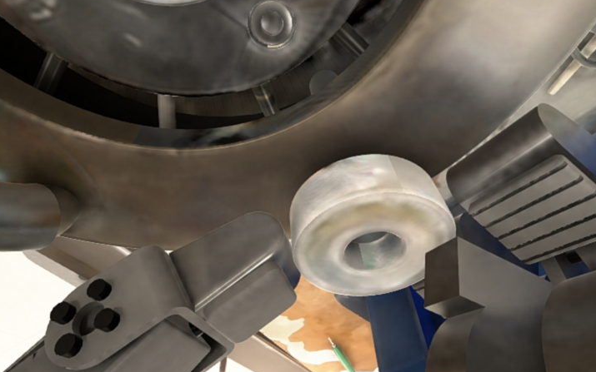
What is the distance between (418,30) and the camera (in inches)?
2.88

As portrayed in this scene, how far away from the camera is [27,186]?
0.084 meters

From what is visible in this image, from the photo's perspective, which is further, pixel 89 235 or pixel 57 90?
pixel 57 90

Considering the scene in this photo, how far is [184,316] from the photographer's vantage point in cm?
6.8

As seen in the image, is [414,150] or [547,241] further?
[414,150]

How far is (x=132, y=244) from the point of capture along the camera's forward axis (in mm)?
107

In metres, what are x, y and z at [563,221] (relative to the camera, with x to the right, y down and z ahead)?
(0.049, 0.007, 0.064)

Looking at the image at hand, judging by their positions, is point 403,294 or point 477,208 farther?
point 403,294

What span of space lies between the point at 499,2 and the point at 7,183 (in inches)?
4.47

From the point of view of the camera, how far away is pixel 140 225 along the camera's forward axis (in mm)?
103

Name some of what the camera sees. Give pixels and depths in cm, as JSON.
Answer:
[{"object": "wooden rod", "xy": [552, 91], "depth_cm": 16.6}, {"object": "thick white ring", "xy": [331, 192], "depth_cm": 7.2}]

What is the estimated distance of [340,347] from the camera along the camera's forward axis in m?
0.314

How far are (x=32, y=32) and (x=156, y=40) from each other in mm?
28

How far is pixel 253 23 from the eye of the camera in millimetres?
87

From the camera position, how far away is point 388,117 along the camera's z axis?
0.086m

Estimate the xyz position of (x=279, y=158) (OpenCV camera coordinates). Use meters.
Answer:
(-0.005, -0.007, 0.091)

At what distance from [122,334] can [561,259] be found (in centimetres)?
9.3

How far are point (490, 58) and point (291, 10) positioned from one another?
0.048m
